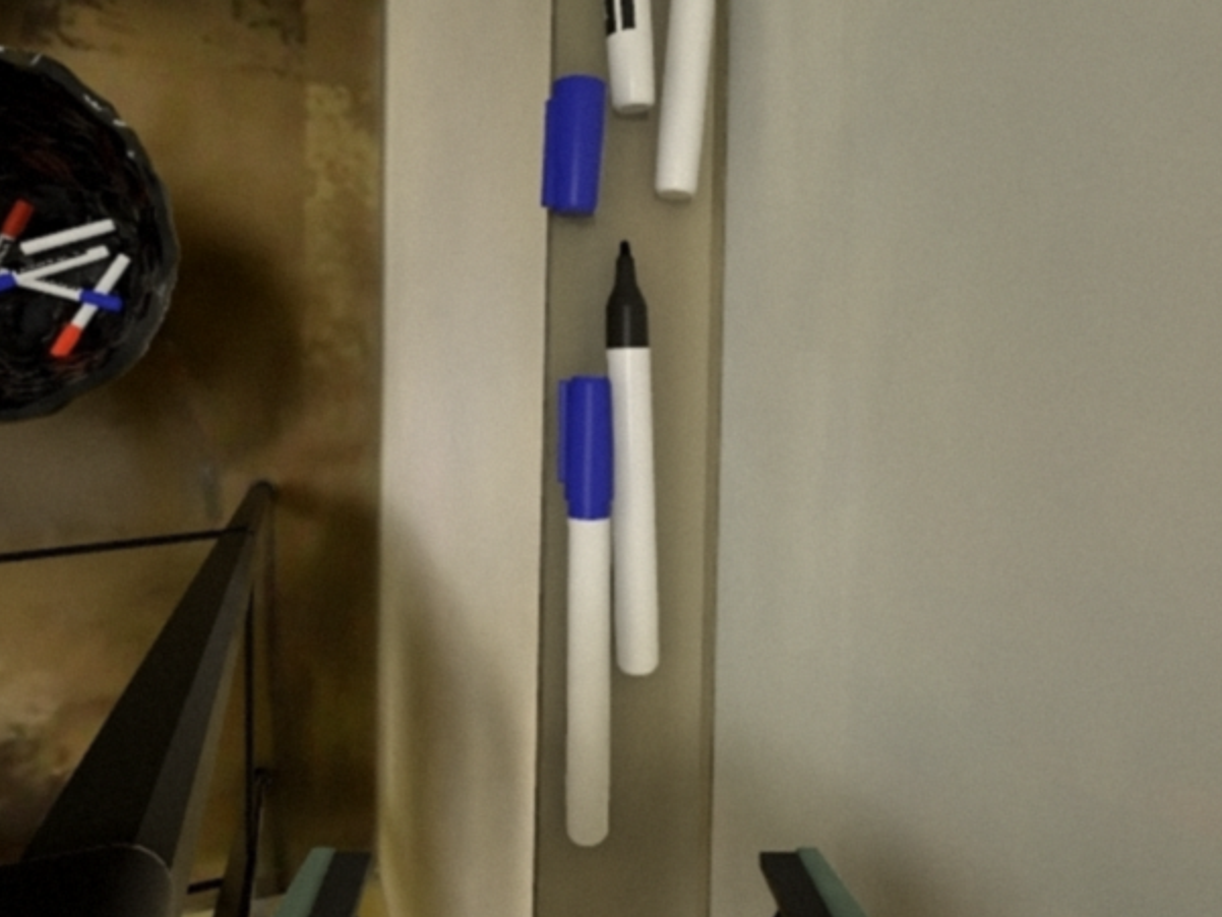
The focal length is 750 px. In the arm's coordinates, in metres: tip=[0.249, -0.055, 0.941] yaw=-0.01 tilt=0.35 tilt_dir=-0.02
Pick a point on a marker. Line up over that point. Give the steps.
Marker: at (629, 1)
Spot straight below the gripper: (307, 444)
Error right in the picture ≈ 0.038 m
Error up in the picture ≈ 0.208 m
Picture right, in the arm's axes = (cos(yaw), sin(yaw)) = (cos(-0.01), sin(-0.01)) = (1.000, -0.010)
Picture up, in the arm's axes = (-sin(yaw), cos(yaw)) = (0.010, 1.000)
Move = error right × picture right + error up × picture up = 0.038 × (1.000, -0.010) + 0.208 × (0.010, 1.000) = (0.040, 0.208) m
Target = tip + move = (0.249, -0.055) + (0.040, 0.208) = (0.289, 0.153) m
Distance to move = √(0.040² + 0.208²) = 0.212 m
Lined up already (within 0.02 m)? 0.212 ≥ 0.02, so no
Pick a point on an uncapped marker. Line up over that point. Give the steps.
Uncapped marker: at (639, 480)
Spot straight below the gripper: (307, 444)
Error right in the picture ≈ 0.042 m
Error up in the picture ≈ 0.073 m (measured in the arm's xy plane; from this camera angle, the point appears below the landing spot)
Picture right, in the arm's axes = (cos(yaw), sin(yaw)) = (cos(-0.01), sin(-0.01)) = (1.000, -0.010)
Picture up, in the arm's axes = (-sin(yaw), cos(yaw)) = (0.010, 1.000)
Move = error right × picture right + error up × picture up = 0.042 × (1.000, -0.010) + 0.073 × (0.010, 1.000) = (0.043, 0.073) m
Target = tip + move = (0.249, -0.055) + (0.043, 0.073) = (0.292, 0.018) m
Distance to move = √(0.043² + 0.073²) = 0.085 m
Lined up already (within 0.02 m)? 0.085 ≥ 0.02, so no
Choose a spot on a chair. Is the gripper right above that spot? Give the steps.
Chair: at (157, 735)
Spot straight below the gripper: (307, 444)
Error right in the picture ≈ -0.113 m
Error up in the picture ≈ -0.090 m
Picture right, in the arm's axes = (cos(yaw), sin(yaw)) = (cos(-0.01), sin(-0.01)) = (1.000, -0.010)
Picture up, in the arm's axes = (-sin(yaw), cos(yaw)) = (0.010, 1.000)
Move = error right × picture right + error up × picture up = -0.113 × (1.000, -0.010) + (-0.090) × (0.010, 1.000) = (-0.114, -0.089) m
Target = tip + move = (0.249, -0.055) + (-0.114, -0.089) = (0.135, -0.144) m
Distance to move = √((-0.114)² + (-0.089)²) = 0.145 m
Lined up (within 0.02 m)? 0.145 ≥ 0.02, so no
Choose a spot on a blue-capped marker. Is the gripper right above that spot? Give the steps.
Blue-capped marker: at (592, 468)
Spot straight below the gripper: (307, 444)
Error right in the picture ≈ 0.027 m
Error up in the picture ≈ 0.077 m (measured in the arm's xy plane; from this camera angle, the point appears below the landing spot)
Picture right, in the arm's axes = (cos(yaw), sin(yaw)) = (cos(-0.01), sin(-0.01)) = (1.000, -0.010)
Picture up, in the arm's axes = (-sin(yaw), cos(yaw)) = (0.010, 1.000)
Move = error right × picture right + error up × picture up = 0.027 × (1.000, -0.010) + 0.077 × (0.010, 1.000) = (0.028, 0.077) m
Target = tip + move = (0.249, -0.055) + (0.028, 0.077) = (0.277, 0.022) m
Distance to move = √(0.028² + 0.077²) = 0.082 m
Lined up (within 0.02 m)? 0.082 ≥ 0.02, so no
